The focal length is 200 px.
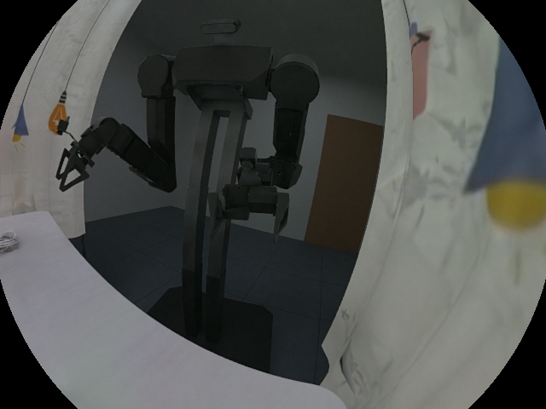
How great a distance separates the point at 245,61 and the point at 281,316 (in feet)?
4.71

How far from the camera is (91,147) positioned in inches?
11.79

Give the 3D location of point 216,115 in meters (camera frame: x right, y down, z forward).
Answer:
(-0.179, -0.281, 0.553)

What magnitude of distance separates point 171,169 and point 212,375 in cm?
62.3

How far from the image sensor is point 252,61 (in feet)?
1.24

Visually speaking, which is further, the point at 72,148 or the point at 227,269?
the point at 227,269

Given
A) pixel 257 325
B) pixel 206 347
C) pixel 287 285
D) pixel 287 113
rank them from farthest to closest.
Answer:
pixel 287 285, pixel 257 325, pixel 206 347, pixel 287 113

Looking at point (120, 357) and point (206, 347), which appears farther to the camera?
point (206, 347)

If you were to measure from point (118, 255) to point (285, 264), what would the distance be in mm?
1780

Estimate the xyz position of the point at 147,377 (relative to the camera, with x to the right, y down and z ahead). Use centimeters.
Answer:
(-13.5, 18.6, 11.7)

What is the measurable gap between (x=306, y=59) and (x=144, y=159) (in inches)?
20.64

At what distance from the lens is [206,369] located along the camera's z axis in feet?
0.52

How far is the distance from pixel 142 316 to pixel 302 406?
9.42 inches

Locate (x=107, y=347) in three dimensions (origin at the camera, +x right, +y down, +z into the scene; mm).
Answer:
(-199, 173, 128)

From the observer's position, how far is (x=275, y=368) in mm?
774

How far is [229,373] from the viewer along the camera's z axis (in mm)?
160

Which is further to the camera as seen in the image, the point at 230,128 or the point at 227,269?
the point at 227,269

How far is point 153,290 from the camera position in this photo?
1.17m

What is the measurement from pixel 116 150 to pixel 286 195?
0.44m

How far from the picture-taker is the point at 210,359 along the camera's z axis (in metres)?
0.17

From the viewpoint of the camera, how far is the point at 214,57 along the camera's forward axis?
0.38 meters

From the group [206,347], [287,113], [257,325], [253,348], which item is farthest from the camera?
[257,325]

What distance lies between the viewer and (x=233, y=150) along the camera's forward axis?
1.769 feet
